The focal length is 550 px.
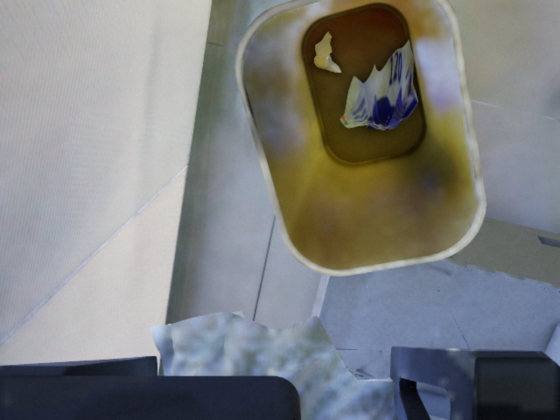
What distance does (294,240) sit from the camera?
0.587 m

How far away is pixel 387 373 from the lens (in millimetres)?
709

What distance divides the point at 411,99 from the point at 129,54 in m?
0.423

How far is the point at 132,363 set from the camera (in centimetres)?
16.6

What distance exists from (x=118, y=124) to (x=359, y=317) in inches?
14.65

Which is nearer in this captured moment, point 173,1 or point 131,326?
point 173,1

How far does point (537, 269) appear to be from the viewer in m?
0.661

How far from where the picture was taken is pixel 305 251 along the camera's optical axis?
1.943 ft

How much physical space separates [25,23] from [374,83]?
0.538 meters

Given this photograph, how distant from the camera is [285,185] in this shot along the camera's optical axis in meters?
0.600

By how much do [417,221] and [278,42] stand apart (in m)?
0.265

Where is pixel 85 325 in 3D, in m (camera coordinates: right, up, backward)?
(-0.191, -0.114, -0.540)

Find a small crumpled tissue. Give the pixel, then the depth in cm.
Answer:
(325, 60), 78.2 cm

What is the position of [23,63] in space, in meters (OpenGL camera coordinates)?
(-0.155, 0.088, -0.331)

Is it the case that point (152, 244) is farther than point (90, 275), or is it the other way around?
point (152, 244)

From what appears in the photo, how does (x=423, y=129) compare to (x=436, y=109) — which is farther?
(x=423, y=129)

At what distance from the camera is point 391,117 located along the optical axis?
771 mm

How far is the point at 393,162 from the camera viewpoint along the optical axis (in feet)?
2.736
